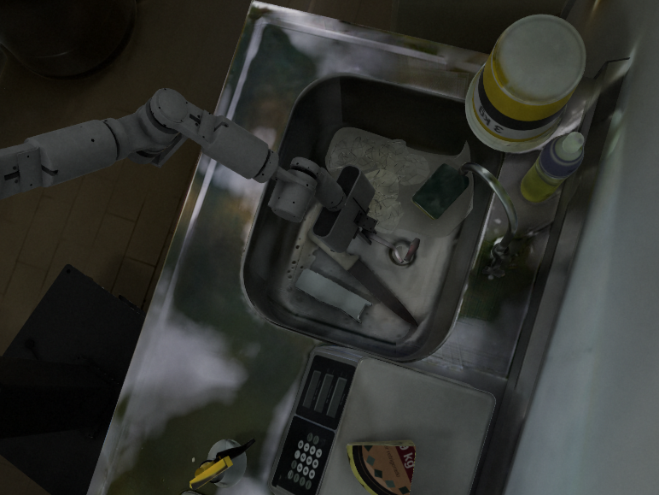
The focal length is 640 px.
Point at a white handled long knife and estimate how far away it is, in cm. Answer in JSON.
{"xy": [386, 296], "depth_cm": 145.4}
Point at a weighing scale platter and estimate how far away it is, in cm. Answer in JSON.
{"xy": [404, 404], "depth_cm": 103.5}
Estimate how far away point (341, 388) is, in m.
1.098
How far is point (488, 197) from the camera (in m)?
1.228
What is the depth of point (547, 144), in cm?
103.1
